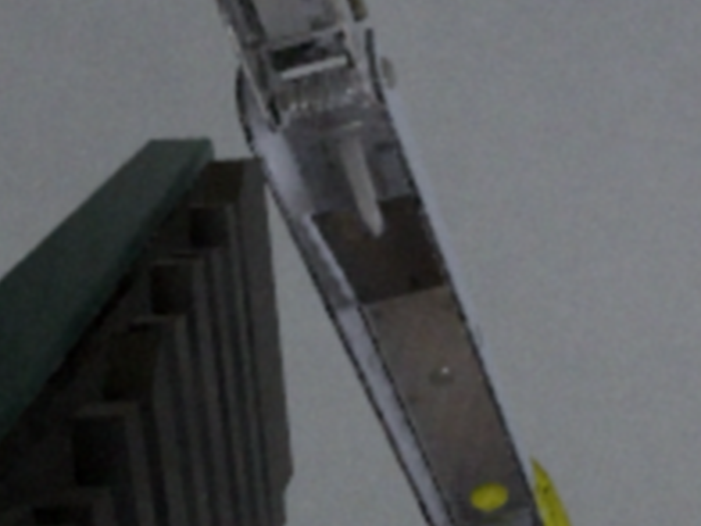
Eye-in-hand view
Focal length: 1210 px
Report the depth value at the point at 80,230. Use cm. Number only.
6.4
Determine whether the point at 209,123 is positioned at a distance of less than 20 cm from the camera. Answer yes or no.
No.
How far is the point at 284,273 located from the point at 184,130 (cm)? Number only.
4.6
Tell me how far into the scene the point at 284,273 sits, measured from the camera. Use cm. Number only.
33.4
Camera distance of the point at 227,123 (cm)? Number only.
32.2
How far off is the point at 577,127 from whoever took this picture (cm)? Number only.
30.6
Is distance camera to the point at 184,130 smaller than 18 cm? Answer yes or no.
No.
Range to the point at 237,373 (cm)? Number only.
7.0
